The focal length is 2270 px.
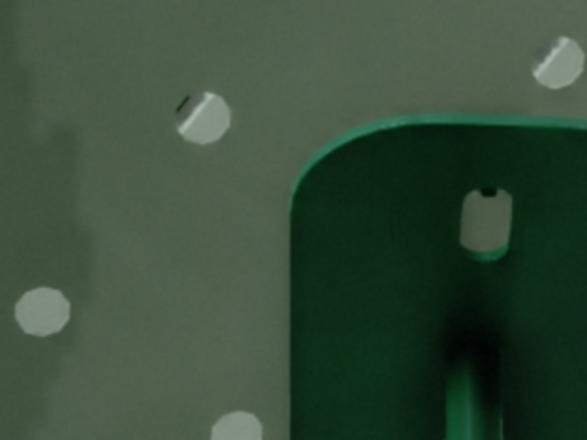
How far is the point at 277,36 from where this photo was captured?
222mm

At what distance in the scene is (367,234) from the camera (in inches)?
5.52

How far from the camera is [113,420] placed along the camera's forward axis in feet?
0.78

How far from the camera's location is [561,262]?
0.14 metres

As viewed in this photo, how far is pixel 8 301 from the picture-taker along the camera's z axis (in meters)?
0.23

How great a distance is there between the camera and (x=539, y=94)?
0.23 metres

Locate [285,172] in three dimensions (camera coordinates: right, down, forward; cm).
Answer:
(-0.1, -0.5, 22.9)

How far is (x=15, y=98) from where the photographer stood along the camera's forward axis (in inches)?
8.64

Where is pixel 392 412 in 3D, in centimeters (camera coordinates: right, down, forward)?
(0.7, 1.3, 15.5)

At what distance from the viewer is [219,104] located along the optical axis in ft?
2.29

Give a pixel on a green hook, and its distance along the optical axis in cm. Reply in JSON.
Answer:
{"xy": [533, 425], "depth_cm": 15.5}
